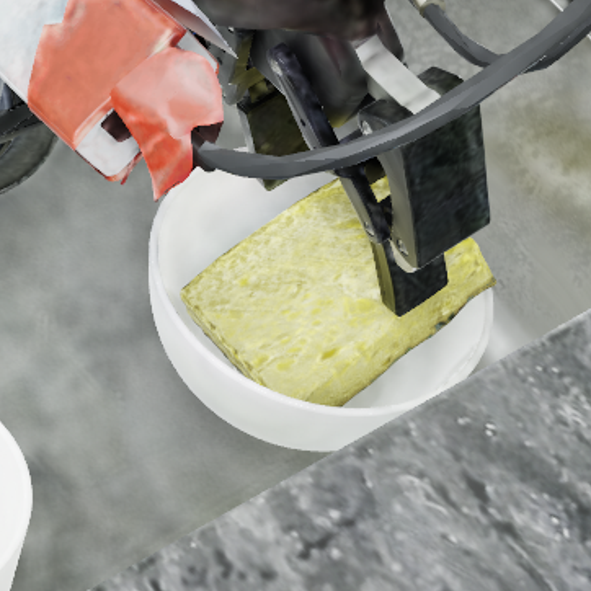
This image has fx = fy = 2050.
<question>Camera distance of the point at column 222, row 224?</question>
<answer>Roughly 28.4 in from the viewpoint.</answer>
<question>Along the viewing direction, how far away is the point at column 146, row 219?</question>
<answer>Around 29.4 in.</answer>
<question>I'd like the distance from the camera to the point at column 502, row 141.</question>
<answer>I'd say 28.3 in.</answer>
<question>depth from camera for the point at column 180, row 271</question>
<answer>27.8 in.</answer>
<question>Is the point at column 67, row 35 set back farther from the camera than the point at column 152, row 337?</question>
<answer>no</answer>
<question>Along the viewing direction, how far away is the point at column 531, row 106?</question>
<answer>27.6 in or so.</answer>
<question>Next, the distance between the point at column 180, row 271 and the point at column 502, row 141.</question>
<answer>Close to 4.8 in.</answer>
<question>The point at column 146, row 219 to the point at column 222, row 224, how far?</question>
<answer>The distance is about 1.5 in.</answer>
